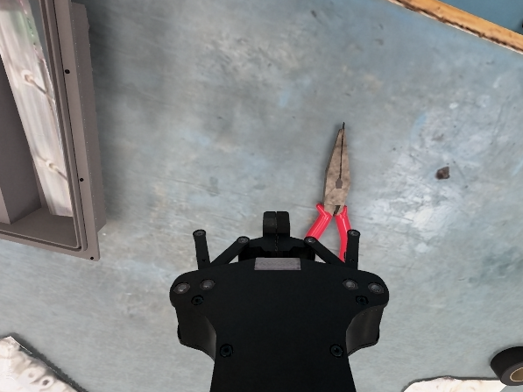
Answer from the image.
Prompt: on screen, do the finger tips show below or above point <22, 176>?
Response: Below

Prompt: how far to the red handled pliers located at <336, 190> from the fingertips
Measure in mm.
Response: 90 millimeters

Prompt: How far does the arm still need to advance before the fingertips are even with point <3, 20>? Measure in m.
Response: 0.048 meters

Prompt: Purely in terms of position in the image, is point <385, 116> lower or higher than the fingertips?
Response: Higher

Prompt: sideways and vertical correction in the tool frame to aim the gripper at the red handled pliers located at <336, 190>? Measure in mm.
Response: Right: 56 millimeters, down: 15 millimeters

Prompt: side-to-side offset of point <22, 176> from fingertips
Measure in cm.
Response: Left: 20.3 centimeters

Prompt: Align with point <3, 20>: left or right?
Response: Left

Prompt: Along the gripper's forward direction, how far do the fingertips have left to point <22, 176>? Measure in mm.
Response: 53 millimeters

